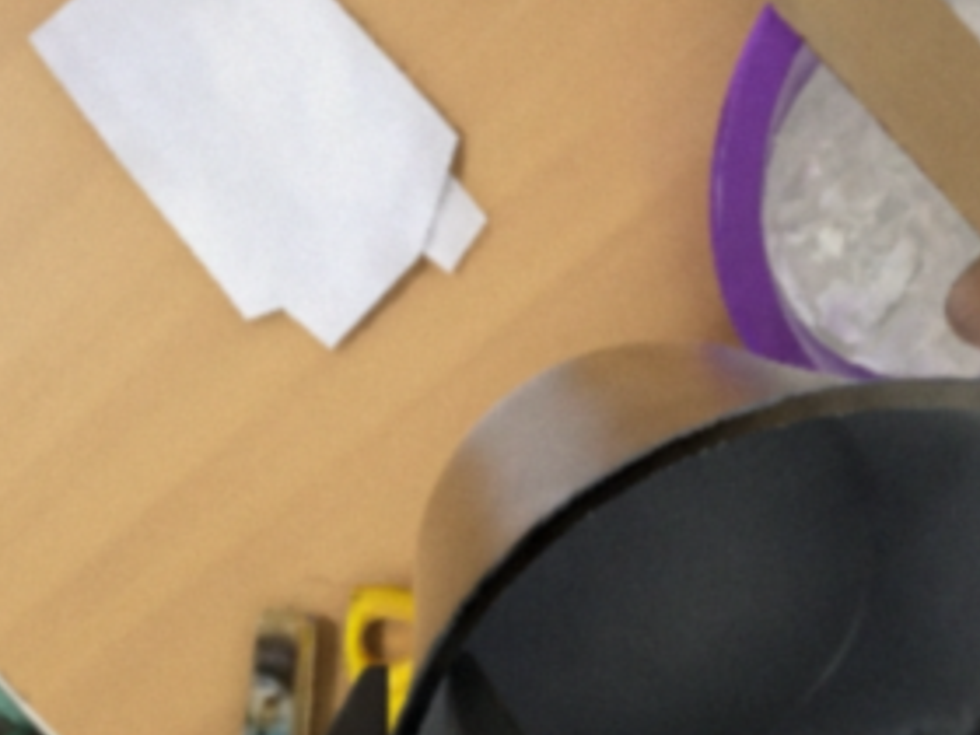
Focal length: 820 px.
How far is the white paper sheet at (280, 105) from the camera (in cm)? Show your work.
True span ≈ 8.1 cm
Edges: (159, 209), (363, 34)
Span in the image = √((363 − 159)² + (209 − 34)²) = 269 px
Distance = focal length × true span ÷ span in the image = 820 × 8.1 ÷ 269 = 24.7 cm
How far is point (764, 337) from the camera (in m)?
0.20
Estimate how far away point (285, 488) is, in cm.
27.7
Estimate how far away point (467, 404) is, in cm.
26.6
